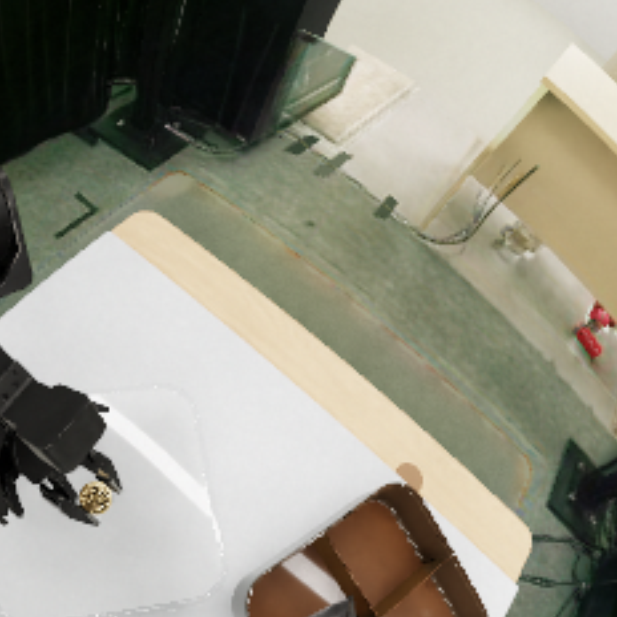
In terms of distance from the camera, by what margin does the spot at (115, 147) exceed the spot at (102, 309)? ~91.3 centimetres
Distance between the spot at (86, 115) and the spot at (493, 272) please ~154.3 centimetres
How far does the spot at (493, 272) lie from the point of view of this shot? ~192.0 centimetres
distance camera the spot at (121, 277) ~66.0 centimetres
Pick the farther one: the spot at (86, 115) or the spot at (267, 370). The spot at (86, 115)
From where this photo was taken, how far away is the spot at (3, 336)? ~56.0 centimetres
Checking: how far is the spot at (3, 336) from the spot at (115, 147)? ~115.2 centimetres
